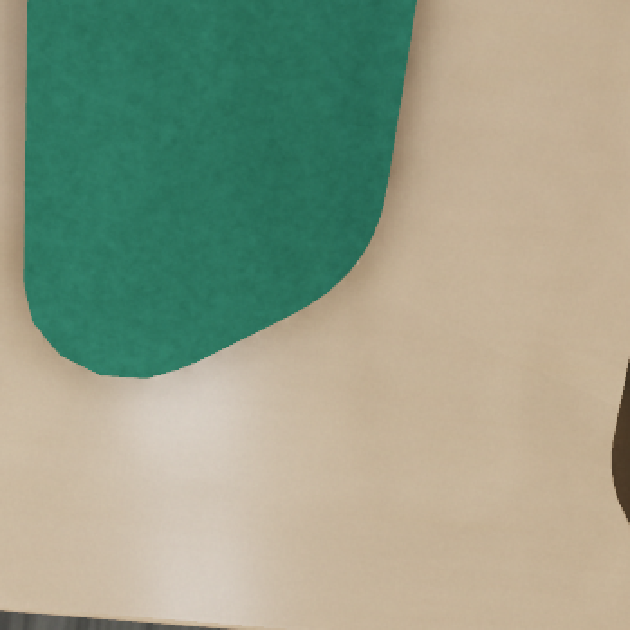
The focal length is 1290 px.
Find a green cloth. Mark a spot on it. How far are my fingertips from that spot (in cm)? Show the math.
Where the fingertips would meet: at (127, 305), depth ≈ 12.0 cm
Green cloth: at (143, 85), depth ≈ 22.2 cm
Ahead = object depth - fingertip depth = 22.2 - 12.0 = 10.2 cm
Right of the fingertips ≈ 0.2 cm
Down from the fingertips ≈ -3.4 cm
Distance = √(ahead² + right² + down²) = √(10.2² + 0.2² + (-3.4)²) = 10.8 cm
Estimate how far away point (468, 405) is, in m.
0.261
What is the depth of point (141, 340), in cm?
24.7
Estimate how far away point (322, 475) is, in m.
0.270
